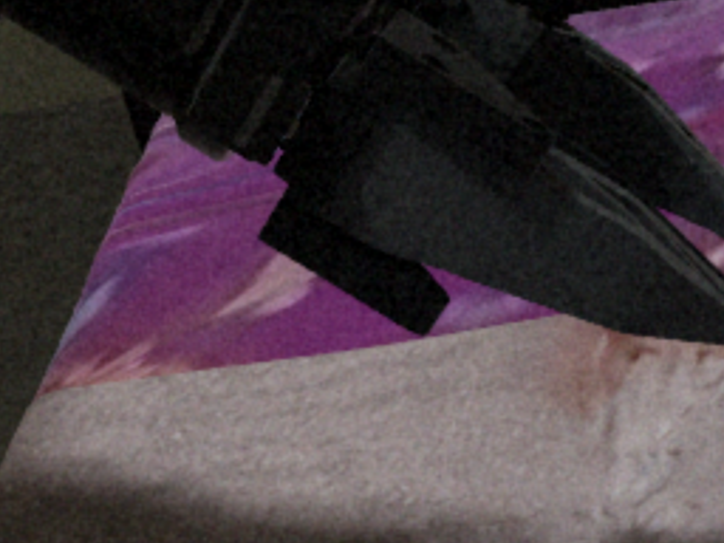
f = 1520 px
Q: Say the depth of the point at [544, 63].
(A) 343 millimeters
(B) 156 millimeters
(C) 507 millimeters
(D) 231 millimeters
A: A
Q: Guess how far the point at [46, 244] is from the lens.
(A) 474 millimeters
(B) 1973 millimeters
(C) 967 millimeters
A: B
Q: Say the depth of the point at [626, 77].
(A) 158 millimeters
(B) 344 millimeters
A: B
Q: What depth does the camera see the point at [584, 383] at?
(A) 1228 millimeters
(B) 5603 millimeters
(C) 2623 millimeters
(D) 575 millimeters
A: D
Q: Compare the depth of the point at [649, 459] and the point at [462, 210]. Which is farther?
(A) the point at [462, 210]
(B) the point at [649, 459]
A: B
